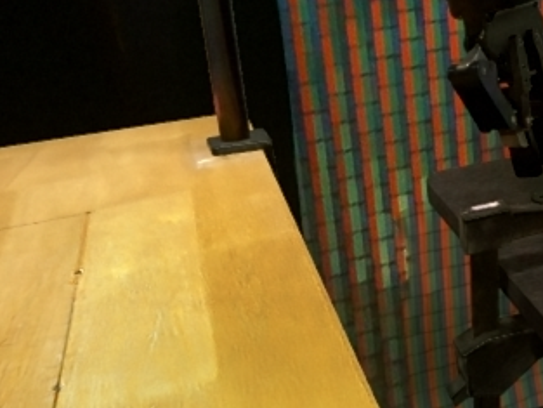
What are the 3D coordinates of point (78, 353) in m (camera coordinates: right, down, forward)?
(-0.098, 0.077, 0.444)

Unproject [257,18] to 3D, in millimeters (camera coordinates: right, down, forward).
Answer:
(-17, -240, 989)

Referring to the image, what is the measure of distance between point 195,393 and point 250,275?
114 millimetres

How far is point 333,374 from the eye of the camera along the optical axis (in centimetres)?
38.6

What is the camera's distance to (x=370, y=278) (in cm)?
122.8

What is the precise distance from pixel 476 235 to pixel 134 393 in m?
0.209

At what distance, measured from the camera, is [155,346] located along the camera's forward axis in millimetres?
437

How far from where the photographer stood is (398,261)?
4.021 feet

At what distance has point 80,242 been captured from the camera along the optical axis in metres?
0.579

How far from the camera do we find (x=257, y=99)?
103.2 centimetres

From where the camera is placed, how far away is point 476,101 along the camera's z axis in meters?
0.513

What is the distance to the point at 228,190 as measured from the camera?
2.077 feet

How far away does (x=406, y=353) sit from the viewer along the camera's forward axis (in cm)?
128.3

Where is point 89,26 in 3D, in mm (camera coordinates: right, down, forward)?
(-205, -206, 921)
